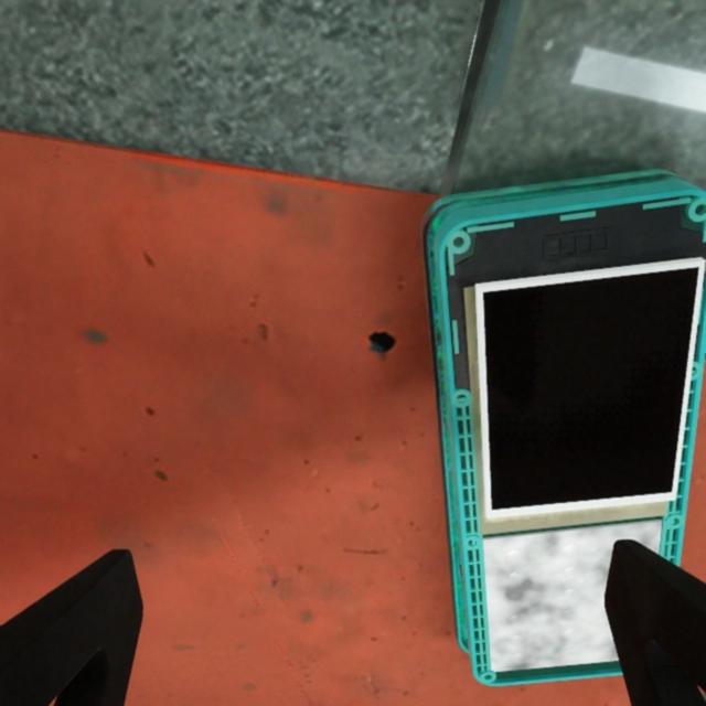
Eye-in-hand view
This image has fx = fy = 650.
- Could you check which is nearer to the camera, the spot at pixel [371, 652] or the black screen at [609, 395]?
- The black screen at [609, 395], it seems.
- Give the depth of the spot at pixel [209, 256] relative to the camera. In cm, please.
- The depth is 13.2 cm.
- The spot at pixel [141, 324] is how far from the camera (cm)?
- About 13.9 cm.
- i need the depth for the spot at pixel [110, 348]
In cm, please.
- Close to 14.1 cm.
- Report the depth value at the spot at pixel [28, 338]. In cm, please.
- Depth: 14.0 cm.
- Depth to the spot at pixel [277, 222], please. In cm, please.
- 12.9 cm, roughly.
